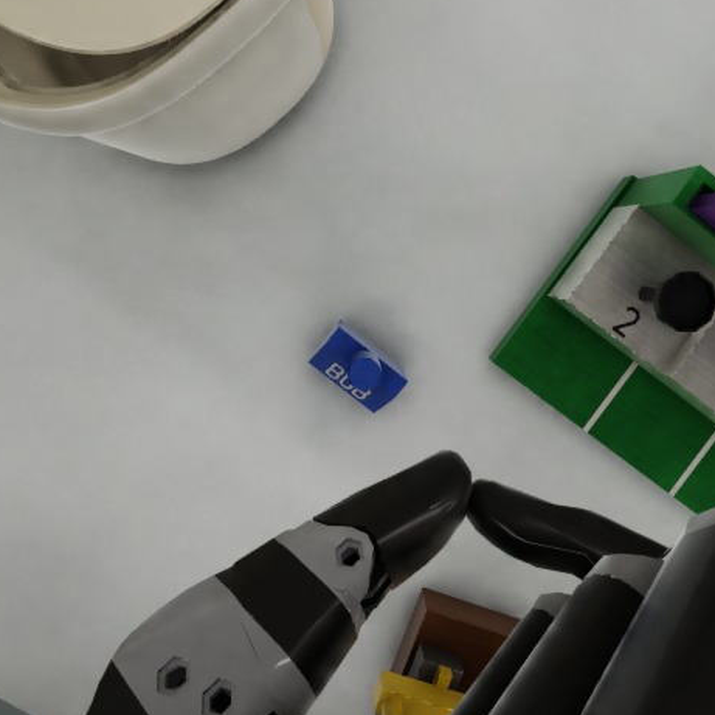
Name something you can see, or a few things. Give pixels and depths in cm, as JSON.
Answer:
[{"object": "blue name block", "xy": [348, 359], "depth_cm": 26.2}]

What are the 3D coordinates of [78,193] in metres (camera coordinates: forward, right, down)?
(0.274, -0.130, -0.079)

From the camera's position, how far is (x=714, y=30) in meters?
0.254

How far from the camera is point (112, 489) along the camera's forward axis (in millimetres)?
303

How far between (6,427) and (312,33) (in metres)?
0.232

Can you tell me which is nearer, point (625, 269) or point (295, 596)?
point (295, 596)

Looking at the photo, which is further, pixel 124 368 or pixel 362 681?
pixel 362 681

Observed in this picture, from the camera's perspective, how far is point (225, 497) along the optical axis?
0.304m

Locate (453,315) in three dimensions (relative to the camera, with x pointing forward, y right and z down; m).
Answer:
(0.285, 0.049, -0.022)

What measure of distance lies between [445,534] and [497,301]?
7.94 inches

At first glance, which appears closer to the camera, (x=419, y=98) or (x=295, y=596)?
(x=295, y=596)

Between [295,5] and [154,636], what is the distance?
17.0cm

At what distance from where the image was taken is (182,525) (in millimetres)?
307

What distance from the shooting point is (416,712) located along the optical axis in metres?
0.273

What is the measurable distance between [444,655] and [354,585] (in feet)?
0.770

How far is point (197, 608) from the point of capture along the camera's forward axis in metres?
0.089

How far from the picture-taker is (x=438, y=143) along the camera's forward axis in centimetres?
26.7

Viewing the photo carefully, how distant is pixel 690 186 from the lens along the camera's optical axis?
0.211 m
